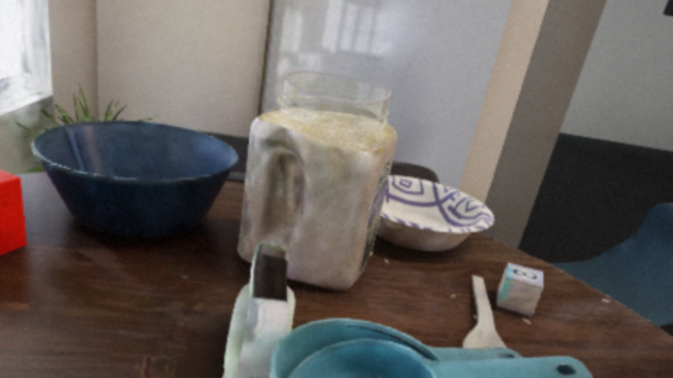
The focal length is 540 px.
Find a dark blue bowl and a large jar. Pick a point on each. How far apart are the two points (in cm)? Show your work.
Dark blue bowl: at (190, 180), depth ≈ 42.6 cm
Large jar: at (325, 190), depth ≈ 39.3 cm
Gap across the image ≈ 10.8 cm
Depth gap = 42.6 − 39.3 = 3.3 cm
Distance = √(gap across the image² + depth gap²) = √(10.8² + 3.3²) = 11.3 cm
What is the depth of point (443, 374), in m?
0.262
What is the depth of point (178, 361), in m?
0.329
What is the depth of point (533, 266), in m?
0.532
